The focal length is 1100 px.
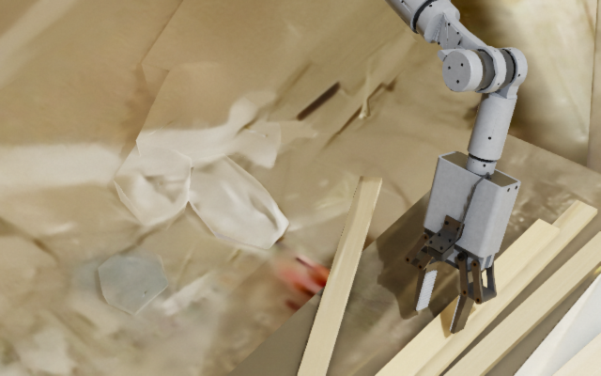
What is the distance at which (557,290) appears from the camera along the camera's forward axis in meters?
1.43

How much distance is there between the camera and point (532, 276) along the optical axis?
1457 millimetres

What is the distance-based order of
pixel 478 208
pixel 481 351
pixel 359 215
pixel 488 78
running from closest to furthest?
pixel 488 78 < pixel 478 208 < pixel 481 351 < pixel 359 215

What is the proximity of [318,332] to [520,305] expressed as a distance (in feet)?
0.86

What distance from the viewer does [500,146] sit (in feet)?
4.18

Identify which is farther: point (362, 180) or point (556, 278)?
point (362, 180)

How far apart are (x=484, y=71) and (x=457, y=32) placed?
0.07 m

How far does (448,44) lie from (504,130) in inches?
4.64

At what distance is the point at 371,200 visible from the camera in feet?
5.25

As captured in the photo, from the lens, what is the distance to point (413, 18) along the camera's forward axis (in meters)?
1.28

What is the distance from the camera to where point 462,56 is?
3.910ft

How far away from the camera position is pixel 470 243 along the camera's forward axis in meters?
1.31

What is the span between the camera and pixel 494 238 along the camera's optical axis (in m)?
1.30

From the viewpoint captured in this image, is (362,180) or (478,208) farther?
(362,180)

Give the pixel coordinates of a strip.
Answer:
(574,270)

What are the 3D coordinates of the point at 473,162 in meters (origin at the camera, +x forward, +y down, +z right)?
(1.286, -0.030, 0.202)

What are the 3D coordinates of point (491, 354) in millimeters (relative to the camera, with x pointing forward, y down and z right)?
(1365, 206, 237)

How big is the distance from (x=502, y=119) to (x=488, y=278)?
8.03 inches
